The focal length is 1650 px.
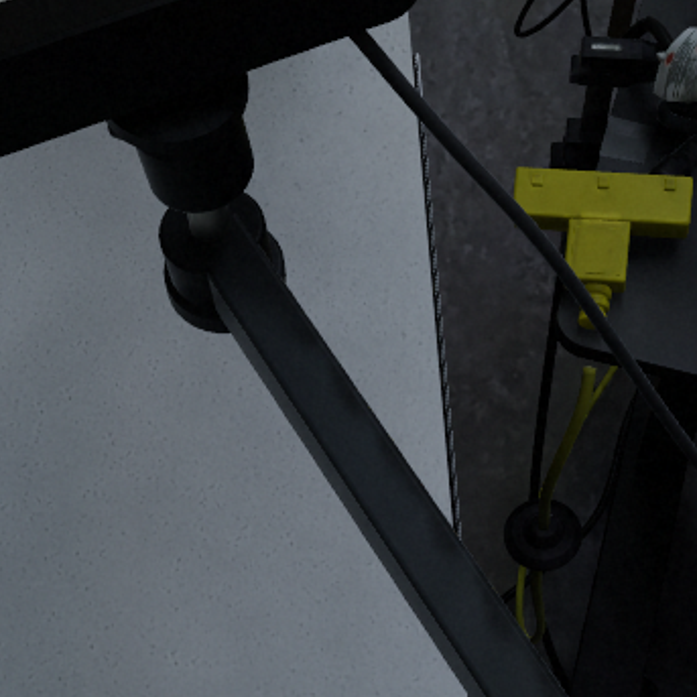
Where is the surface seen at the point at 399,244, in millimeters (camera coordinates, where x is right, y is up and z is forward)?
(29, 60, 949)

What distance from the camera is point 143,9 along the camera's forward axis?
44.7 centimetres

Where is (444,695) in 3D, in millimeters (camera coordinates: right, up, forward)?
(48, -174, 821)

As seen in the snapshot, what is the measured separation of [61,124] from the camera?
17.92 inches

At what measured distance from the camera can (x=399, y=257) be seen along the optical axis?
0.946 metres

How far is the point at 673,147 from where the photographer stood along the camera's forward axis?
3.477 ft

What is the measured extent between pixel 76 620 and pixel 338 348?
0.677 feet

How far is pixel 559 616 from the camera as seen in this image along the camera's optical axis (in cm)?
174.2

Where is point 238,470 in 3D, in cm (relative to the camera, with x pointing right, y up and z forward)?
(-5.9, -6.5, 88.4)

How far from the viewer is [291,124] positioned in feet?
3.255

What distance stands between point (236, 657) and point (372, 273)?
0.237m

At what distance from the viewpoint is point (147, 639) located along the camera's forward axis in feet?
2.756

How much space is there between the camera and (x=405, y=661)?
831mm

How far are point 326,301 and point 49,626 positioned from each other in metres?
0.236

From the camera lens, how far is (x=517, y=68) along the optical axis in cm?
209.3
